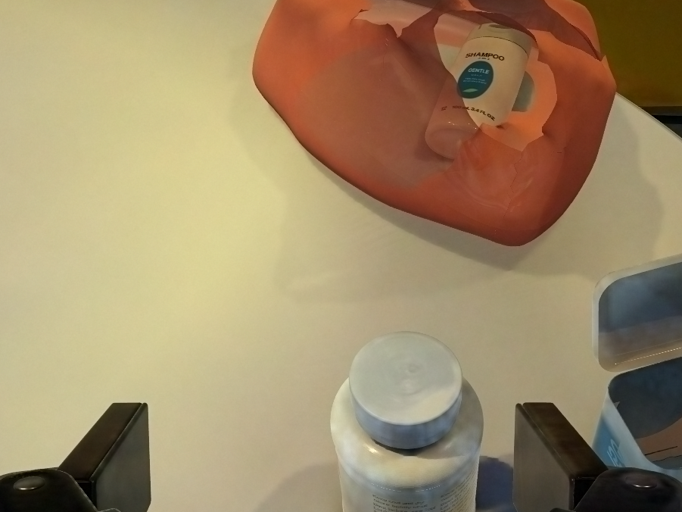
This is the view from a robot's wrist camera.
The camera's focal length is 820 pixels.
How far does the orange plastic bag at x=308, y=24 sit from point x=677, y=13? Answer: 96.9 centimetres.
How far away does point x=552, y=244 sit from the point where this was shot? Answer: 44.9 centimetres.
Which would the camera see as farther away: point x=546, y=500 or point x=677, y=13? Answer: Point x=677, y=13.
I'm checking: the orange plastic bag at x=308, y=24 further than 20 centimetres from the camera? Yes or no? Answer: Yes.
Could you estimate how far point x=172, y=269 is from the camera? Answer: 45.7 centimetres.
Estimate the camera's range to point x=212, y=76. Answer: 58.6 centimetres.
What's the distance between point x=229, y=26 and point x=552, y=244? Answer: 32.2 centimetres.
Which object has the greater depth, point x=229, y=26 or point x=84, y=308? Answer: Point x=229, y=26.
